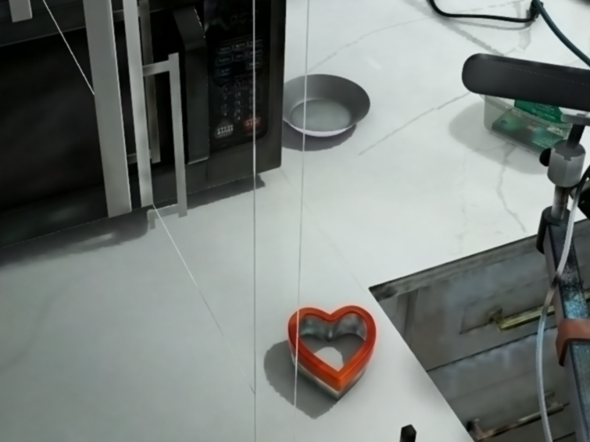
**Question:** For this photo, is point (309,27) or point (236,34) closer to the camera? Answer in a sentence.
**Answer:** It looks like point (236,34) is nearer.

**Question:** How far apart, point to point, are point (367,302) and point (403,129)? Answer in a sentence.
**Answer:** I get 0.34 m.

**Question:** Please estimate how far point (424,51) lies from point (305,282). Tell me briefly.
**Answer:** Best guess: 0.52 m.

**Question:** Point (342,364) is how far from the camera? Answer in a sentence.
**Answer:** The depth is 1.30 m.

